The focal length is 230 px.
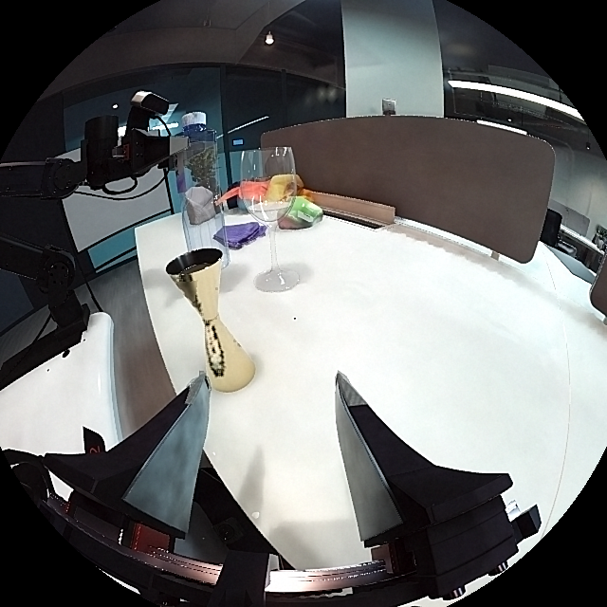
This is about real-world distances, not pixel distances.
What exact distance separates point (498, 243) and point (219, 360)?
65.0 centimetres

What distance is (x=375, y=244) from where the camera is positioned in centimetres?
49.4

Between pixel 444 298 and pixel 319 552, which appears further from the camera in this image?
pixel 444 298

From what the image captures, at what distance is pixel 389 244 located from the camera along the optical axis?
1.626ft

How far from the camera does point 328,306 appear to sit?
12.10 inches

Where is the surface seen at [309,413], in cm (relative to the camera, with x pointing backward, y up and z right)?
(-18.3, -9.4, 0.5)

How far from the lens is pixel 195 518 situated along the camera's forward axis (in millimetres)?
383

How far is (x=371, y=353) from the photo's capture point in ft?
0.777

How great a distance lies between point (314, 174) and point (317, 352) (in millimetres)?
810

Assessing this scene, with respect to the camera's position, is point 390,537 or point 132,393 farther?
point 132,393

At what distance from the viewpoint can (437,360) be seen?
0.721 feet

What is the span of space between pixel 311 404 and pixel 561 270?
94.1cm

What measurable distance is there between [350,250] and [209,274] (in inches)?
14.46

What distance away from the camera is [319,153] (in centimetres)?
75.1

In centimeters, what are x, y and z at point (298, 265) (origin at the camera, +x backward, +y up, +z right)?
(-41.2, 6.9, -0.9)

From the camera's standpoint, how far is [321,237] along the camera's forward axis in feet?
1.740

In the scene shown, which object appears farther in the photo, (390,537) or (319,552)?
(319,552)
